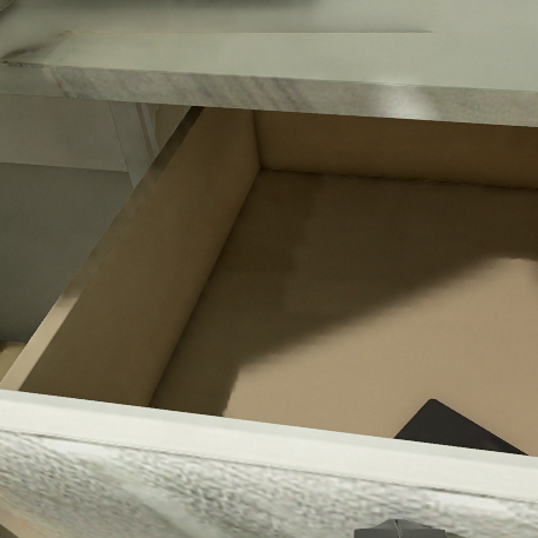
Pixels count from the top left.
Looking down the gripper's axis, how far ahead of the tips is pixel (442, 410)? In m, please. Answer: About 0.163 m.
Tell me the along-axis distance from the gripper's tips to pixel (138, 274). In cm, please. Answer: About 13.8 cm.
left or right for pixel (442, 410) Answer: Right.
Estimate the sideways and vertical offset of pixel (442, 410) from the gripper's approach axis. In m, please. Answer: Right: 0.035 m, then up: 0.017 m.
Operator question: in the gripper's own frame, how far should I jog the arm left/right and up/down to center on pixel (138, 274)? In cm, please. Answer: Left: 13.3 cm, then up: 9.3 cm.
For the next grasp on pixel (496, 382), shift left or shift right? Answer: Right.
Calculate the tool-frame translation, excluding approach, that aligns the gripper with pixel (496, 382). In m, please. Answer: Right: 0.069 m, then up: 0.031 m.
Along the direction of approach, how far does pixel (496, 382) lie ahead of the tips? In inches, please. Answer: About 7.2 in.
